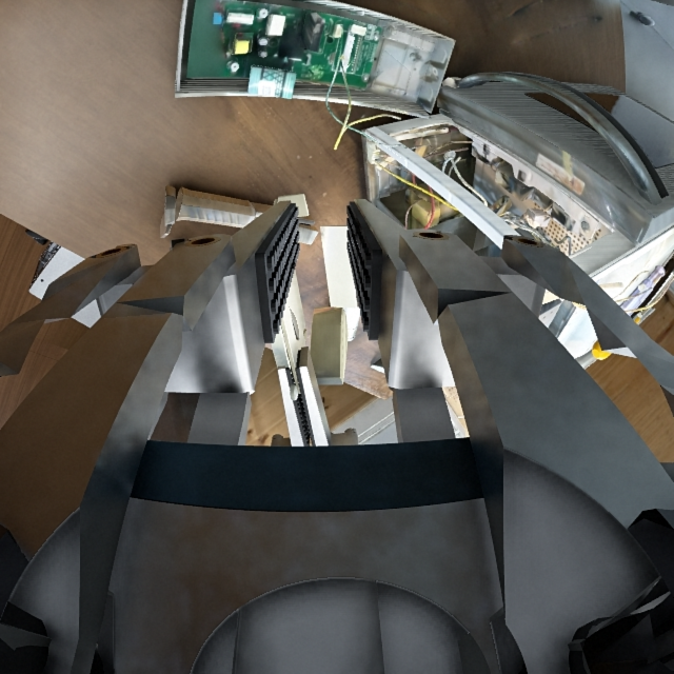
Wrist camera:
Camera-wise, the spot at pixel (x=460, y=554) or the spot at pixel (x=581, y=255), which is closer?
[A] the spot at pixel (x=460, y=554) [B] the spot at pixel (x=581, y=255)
A
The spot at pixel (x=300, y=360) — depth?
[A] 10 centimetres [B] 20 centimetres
B
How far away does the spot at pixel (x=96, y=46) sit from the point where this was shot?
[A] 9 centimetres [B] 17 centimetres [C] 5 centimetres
B
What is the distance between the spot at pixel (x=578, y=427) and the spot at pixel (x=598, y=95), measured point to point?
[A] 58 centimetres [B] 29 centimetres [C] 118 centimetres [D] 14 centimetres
A
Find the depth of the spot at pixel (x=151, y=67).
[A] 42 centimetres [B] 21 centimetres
B
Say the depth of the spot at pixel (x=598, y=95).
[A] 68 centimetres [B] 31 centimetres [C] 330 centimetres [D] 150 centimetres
B
